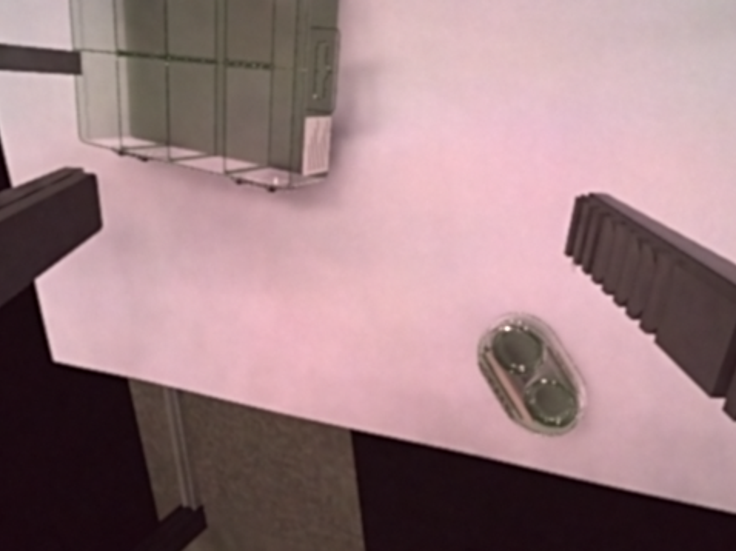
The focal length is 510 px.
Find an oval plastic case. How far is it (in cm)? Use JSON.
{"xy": [533, 367], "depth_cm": 24.5}
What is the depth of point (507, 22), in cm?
23.8
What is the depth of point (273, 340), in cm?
36.2
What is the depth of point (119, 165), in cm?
41.2
